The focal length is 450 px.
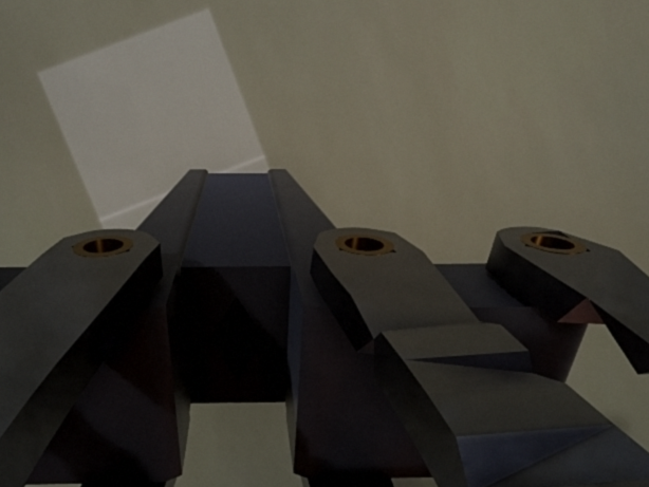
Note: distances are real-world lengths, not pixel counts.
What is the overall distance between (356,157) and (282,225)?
107 mm

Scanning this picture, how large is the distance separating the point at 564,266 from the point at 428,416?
2.7cm

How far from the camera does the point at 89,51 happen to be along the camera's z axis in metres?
0.151

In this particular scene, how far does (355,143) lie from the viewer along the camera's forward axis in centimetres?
17.1

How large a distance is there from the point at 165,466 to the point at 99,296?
0.027m

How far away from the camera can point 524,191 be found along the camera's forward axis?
185mm

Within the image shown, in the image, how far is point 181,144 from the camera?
0.157 meters

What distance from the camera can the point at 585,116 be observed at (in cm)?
19.1

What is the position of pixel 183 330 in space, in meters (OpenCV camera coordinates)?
(-0.018, 0.011, 0.054)

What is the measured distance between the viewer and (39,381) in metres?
0.023

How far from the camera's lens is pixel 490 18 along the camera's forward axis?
183mm

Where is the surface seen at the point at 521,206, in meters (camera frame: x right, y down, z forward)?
(0.071, -0.012, 0.185)

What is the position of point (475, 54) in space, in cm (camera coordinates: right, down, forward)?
(5.2, -6.6, 18.2)

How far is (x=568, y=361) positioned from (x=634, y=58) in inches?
7.27

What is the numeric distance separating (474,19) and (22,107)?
0.162 metres

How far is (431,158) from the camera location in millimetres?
177

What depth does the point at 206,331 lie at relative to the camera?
57 millimetres
